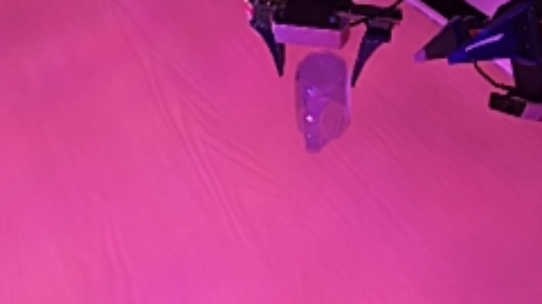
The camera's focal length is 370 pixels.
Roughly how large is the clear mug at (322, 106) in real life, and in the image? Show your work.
True span: about 12.6 cm
Opposite edges: (322, 52), (322, 148)
Apparent span = 148 - 52 = 96 px
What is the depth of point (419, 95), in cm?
56.0
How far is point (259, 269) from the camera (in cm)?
42.2
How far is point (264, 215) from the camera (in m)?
0.457
